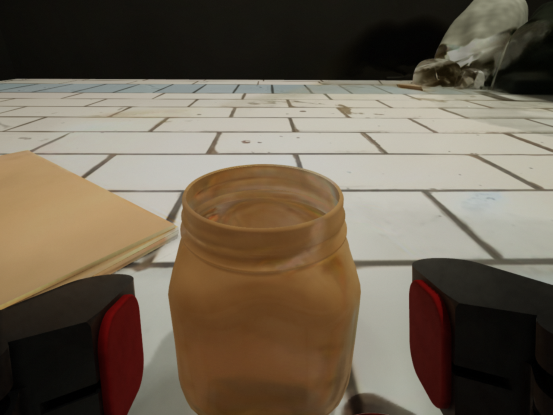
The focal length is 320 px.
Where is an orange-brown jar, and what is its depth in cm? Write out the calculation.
Location: (241, 296)
Edge pixels: (168, 289), (360, 289)
Apparent size = 360 − 168 = 192 px
True size ≈ 6.6 cm
Distance from the camera = focal length × true size / apparent size = 320 × 6.6 / 192 = 11.0 cm
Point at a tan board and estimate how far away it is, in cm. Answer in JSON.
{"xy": [108, 270], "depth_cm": 22.0}
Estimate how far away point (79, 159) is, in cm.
44.5
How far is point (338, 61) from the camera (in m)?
1.446
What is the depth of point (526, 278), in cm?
10.0
